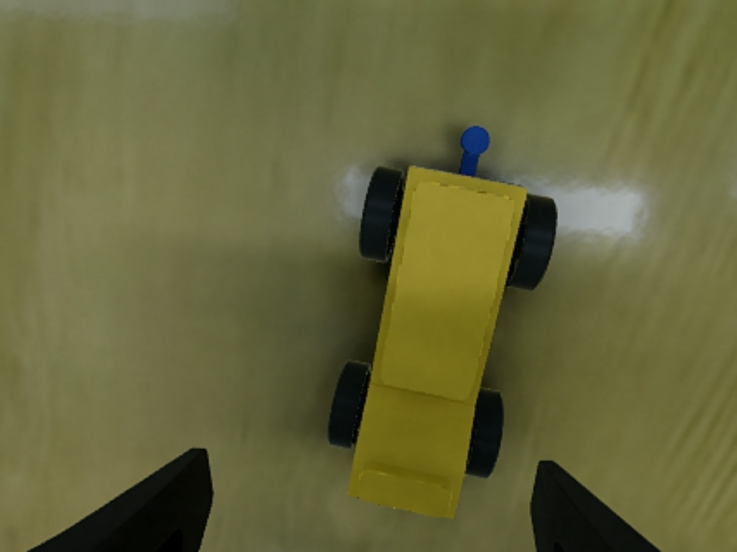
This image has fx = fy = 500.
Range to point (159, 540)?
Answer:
about 8.4 cm
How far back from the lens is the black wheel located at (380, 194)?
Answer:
about 13.3 cm
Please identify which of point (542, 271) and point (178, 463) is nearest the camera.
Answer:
point (178, 463)
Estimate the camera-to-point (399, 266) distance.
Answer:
about 13.1 cm
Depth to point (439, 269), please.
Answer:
about 12.9 cm
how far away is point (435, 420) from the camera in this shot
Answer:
about 14.1 cm
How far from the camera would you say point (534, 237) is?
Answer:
about 12.8 cm
